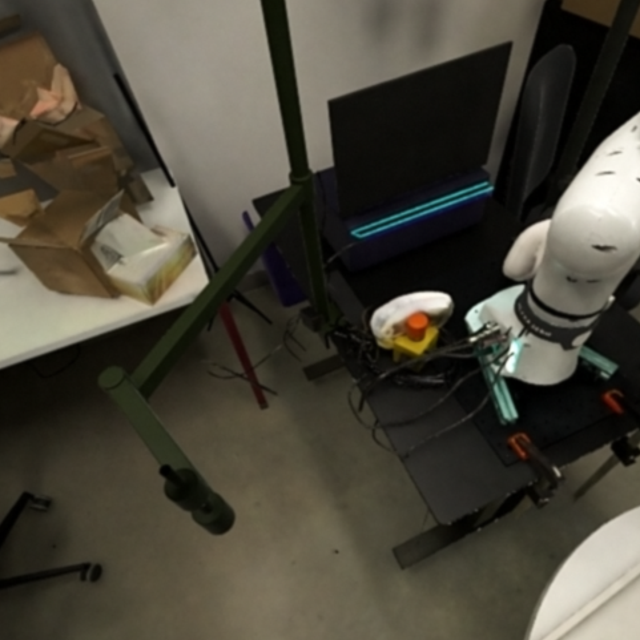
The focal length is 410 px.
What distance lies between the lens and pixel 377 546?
1.343 metres

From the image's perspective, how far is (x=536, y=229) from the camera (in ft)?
2.745

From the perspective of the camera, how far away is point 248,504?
149.6 cm

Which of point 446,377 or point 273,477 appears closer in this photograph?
point 446,377

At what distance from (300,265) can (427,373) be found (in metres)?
0.452

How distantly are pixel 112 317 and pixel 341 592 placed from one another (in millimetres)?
1118

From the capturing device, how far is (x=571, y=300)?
1.958 feet

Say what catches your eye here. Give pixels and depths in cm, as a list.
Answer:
- computer (406,127): 88.7 cm

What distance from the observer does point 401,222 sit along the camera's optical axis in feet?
3.314

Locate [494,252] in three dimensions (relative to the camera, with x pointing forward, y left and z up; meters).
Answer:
(1.051, -0.437, 0.160)

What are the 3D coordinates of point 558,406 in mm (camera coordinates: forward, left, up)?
(744, -446, -165)

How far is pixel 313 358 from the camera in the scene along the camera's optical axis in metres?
1.922

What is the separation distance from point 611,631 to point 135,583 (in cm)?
142.1

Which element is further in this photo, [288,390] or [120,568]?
[288,390]

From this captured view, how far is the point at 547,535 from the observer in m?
1.300

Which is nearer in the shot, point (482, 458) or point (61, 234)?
point (482, 458)

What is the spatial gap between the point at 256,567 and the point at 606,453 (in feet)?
4.433

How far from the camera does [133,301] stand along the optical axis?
123.7 cm
